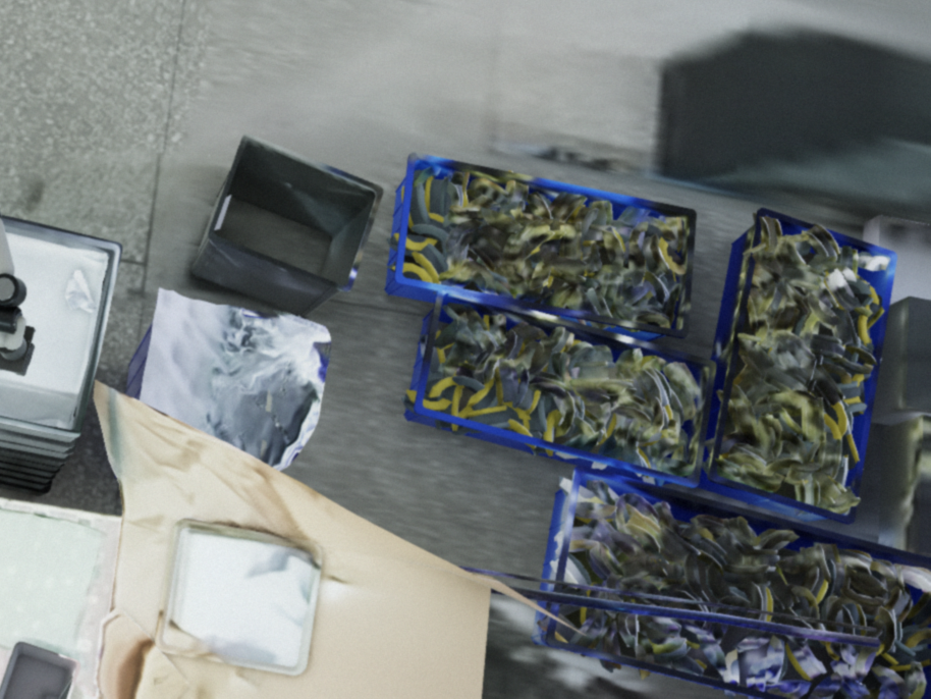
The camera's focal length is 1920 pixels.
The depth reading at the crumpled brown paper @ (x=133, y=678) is 13.4ft.
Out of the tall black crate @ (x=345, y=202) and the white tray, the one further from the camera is the tall black crate.
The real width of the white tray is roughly 1.1ft.
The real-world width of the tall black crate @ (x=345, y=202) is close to 1.3ft.
